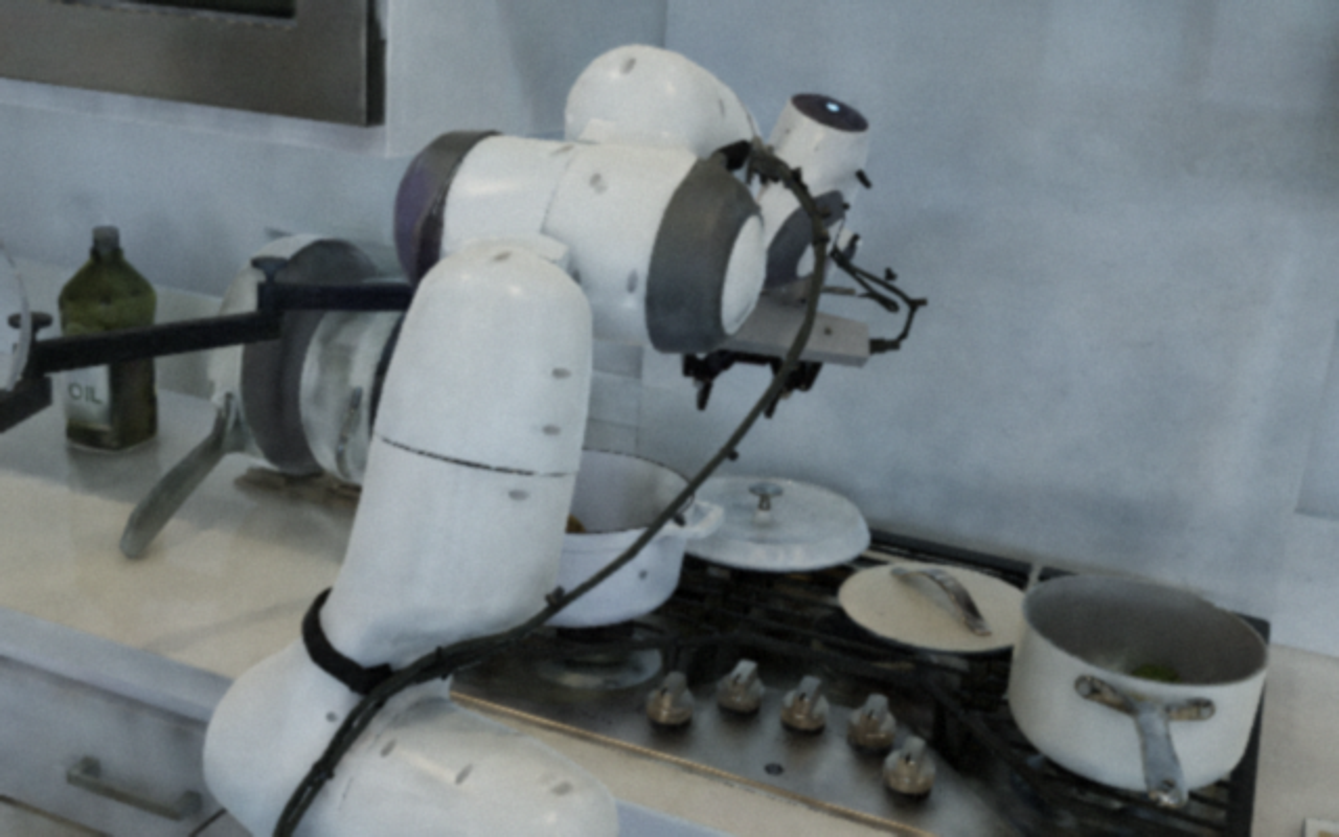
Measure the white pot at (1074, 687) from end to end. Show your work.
Real size: about 19.2 cm
Endpoints: (1015, 645), (1252, 724)
Size in the image = sqrt((1252 - 1015)^2 + (724 - 645)^2) = 250 px
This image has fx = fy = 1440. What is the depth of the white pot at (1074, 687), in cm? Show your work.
Distance = focal length * real size / size in the image = 1440 * 19.2 / 250 = 110.6 cm
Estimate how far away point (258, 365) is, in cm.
176.4
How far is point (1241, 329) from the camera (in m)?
1.493
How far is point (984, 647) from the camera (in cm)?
136.0
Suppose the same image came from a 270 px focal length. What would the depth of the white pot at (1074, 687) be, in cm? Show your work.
Distance = focal length * real size / size in the image = 270 * 19.2 / 250 = 20.7 cm
